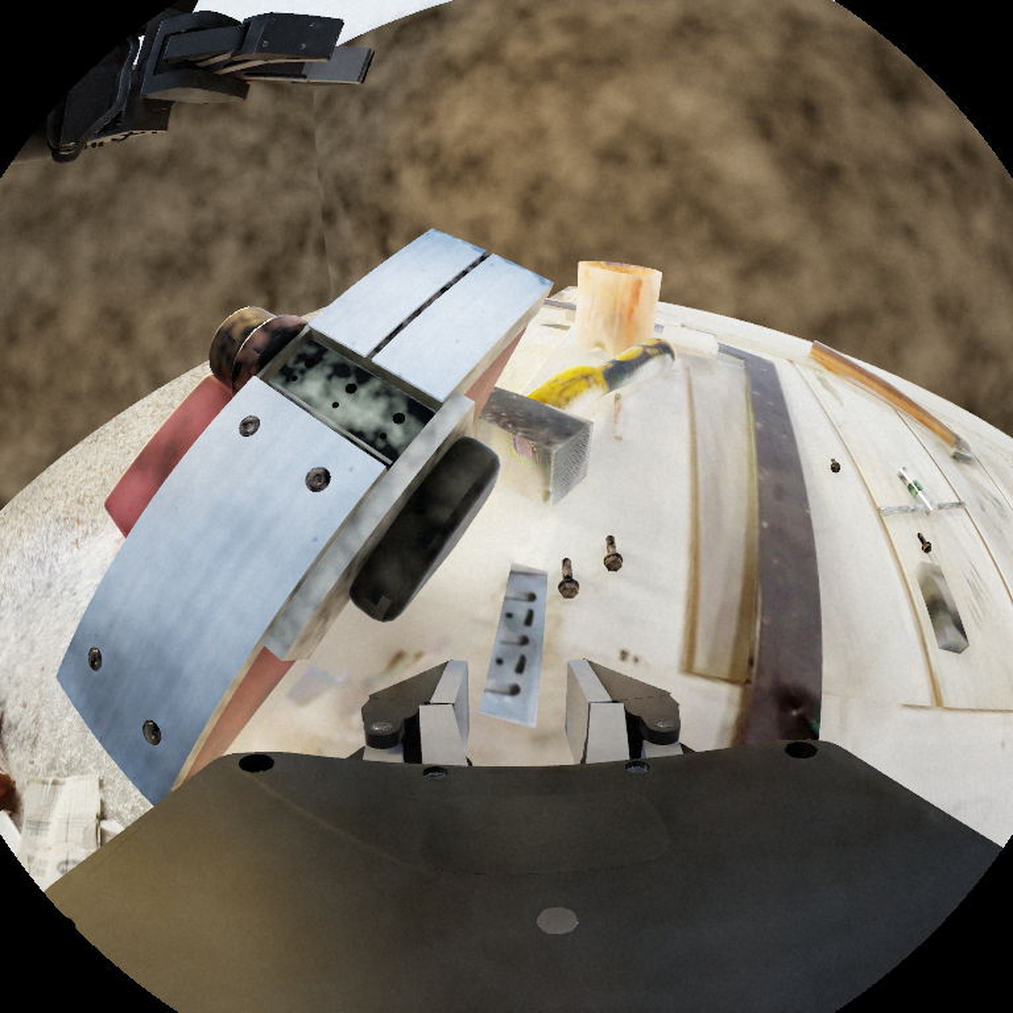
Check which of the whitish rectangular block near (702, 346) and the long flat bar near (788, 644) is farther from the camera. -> The whitish rectangular block.
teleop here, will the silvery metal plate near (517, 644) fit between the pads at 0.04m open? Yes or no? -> Yes.
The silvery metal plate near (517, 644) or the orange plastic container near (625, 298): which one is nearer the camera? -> The silvery metal plate.
